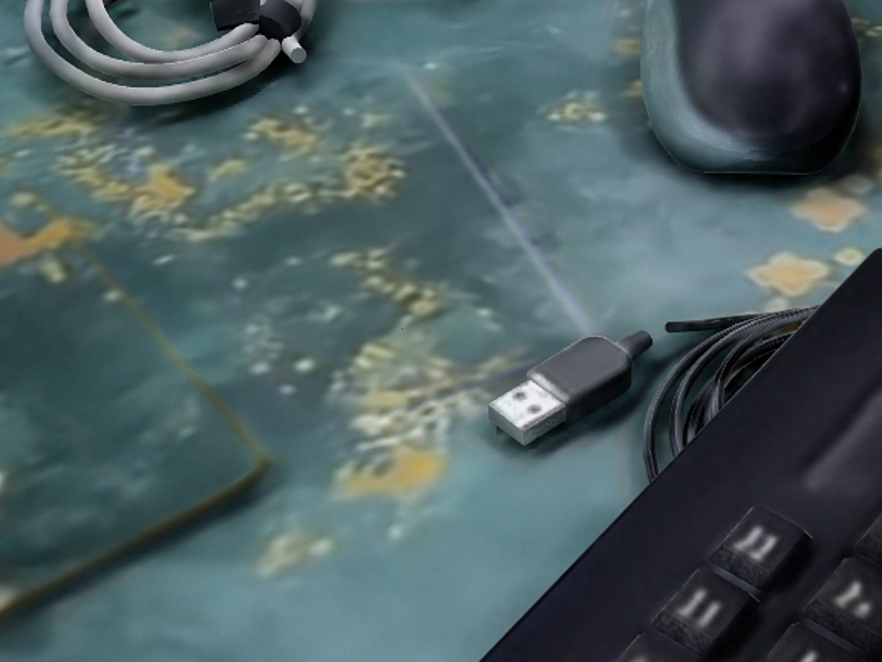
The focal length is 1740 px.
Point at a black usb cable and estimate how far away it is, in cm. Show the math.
Pixel: (562, 380)
Endpoints: (555, 354), (591, 413)
Span in pixels = √((591 - 555)² + (413 - 354)²) = 69 px
Physical span ≈ 1.6 cm
Depth = focal length × physical span / span in pixels = 1740 × 1.6 / 69 = 40.3 cm
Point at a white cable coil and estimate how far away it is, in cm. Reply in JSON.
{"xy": [259, 32], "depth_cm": 49.0}
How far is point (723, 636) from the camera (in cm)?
29.9
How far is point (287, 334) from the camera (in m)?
0.41
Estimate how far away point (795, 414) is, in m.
0.34
